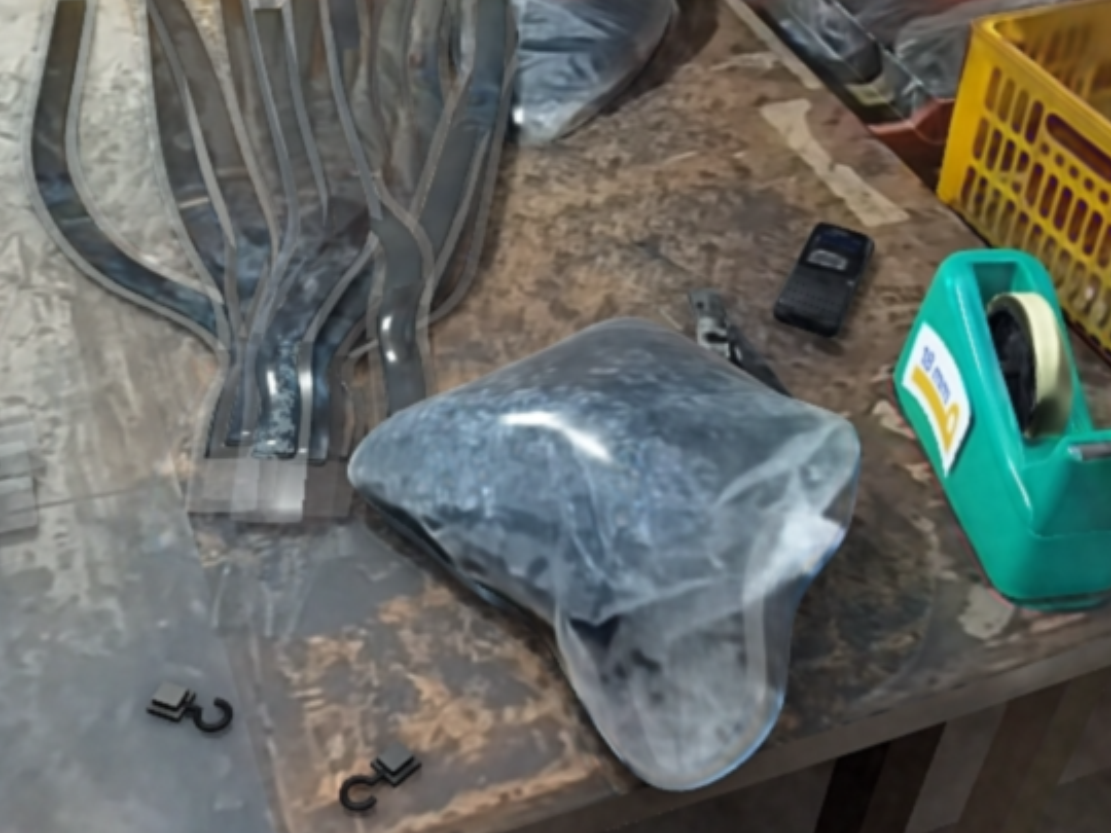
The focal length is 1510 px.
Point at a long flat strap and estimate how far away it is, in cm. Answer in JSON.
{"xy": [480, 89], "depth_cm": 118.8}
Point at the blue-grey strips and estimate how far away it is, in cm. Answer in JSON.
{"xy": [330, 235], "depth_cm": 105.3}
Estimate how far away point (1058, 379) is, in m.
0.853
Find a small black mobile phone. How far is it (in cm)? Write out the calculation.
Position in the image: (840, 266)
Edge pixels: (794, 265), (855, 292)
Apparent size = sqrt((855 - 794)^2 + (292 - 265)^2) = 67 px
True size: about 4.8 cm
Distance from the camera = focal length * true size / apparent size = 1510 * 4.8 / 67 = 108.2 cm
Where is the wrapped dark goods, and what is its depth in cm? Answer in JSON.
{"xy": [591, 11], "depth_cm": 126.4}
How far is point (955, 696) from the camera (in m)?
0.816
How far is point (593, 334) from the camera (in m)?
0.910
